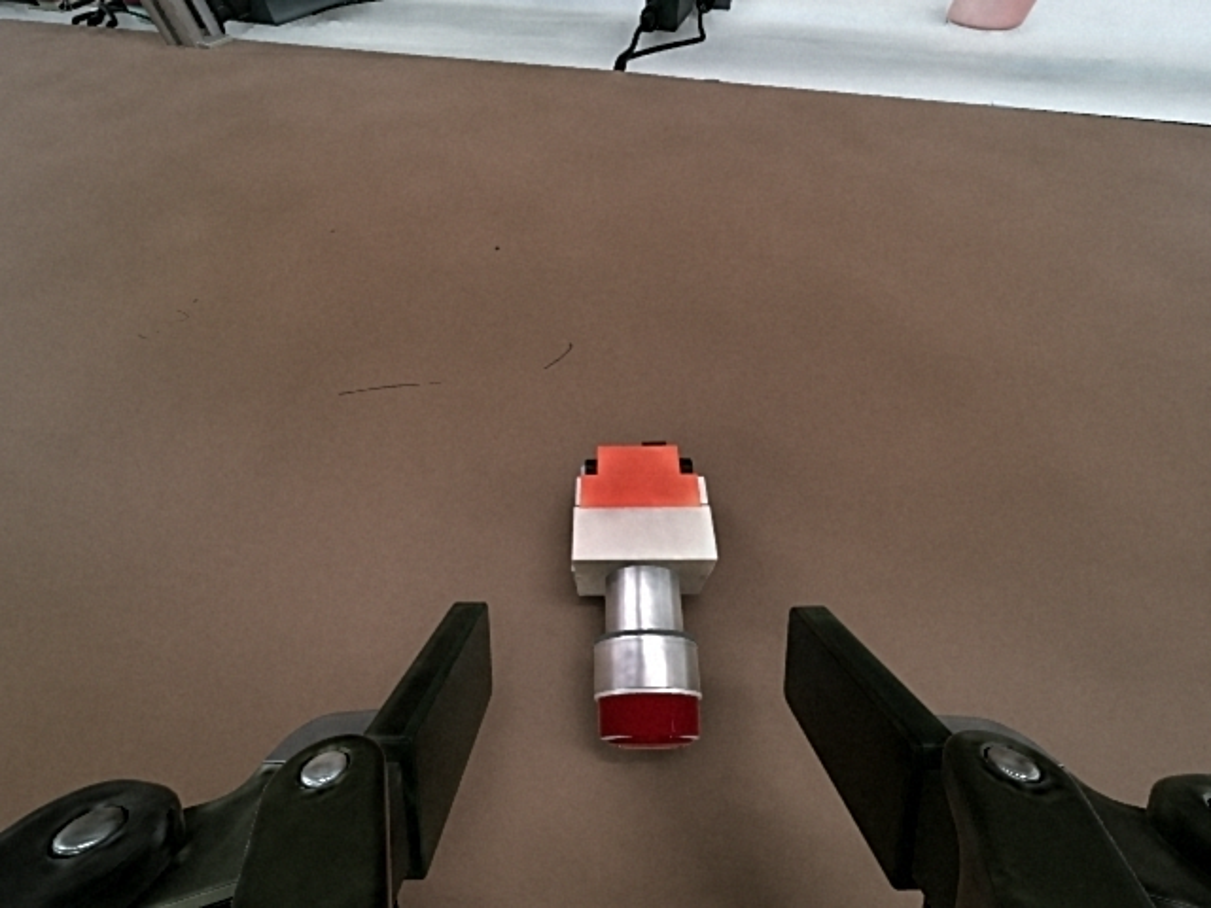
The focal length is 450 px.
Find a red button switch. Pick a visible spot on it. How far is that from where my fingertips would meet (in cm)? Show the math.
Where the fingertips would meet: pixel (640, 632), depth ≈ 10.0 cm
Red button switch: pixel (617, 517), depth ≈ 12.5 cm
Ahead = object depth - fingertip depth = 12.5 - 10.0 = 2.5 cm
Right of the fingertips ≈ -0.4 cm
Down from the fingertips ≈ -2.2 cm
Total distance = √(ahead² + right² + down²) = √(2.5² + (-0.4)² + (-2.2)²) = 3.4 cm
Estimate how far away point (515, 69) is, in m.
0.42
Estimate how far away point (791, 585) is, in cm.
14.5
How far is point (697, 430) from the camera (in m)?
0.18
